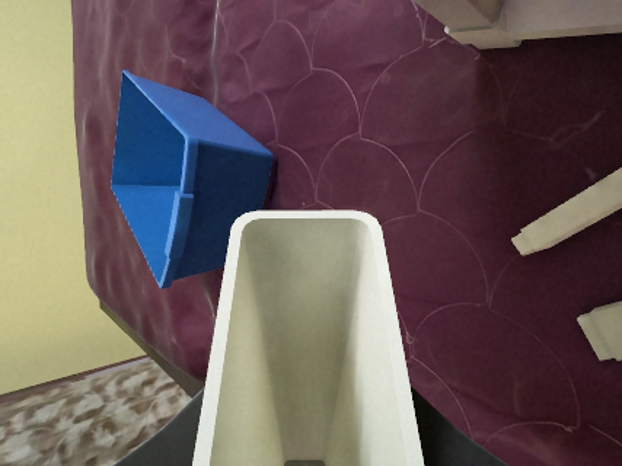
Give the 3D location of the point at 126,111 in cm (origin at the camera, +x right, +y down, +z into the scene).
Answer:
(-34.4, -22.6, 71.8)

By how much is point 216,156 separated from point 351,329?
47.1cm

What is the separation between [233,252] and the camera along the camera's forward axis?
0.165 feet

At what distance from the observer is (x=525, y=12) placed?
28.5 centimetres

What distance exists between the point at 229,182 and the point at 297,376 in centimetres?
46.9

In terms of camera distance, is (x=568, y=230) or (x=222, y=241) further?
(x=222, y=241)

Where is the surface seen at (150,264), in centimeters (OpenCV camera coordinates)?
(-25.0, 4.9, 60.3)

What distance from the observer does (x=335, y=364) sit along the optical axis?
0.300 ft

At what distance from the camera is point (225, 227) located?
1.889 ft

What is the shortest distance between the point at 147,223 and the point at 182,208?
0.246 m

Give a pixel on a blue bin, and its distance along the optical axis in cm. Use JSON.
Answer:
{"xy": [178, 210], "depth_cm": 48.7}

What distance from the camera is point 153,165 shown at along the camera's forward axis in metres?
0.793

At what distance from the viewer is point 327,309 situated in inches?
2.88

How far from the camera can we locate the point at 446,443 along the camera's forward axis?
0.145 feet

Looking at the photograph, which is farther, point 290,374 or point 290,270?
point 290,374

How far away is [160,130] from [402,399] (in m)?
0.816

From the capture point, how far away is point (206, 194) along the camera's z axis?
1.712 ft

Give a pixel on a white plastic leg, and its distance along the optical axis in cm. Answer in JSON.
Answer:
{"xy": [574, 211], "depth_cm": 28.8}
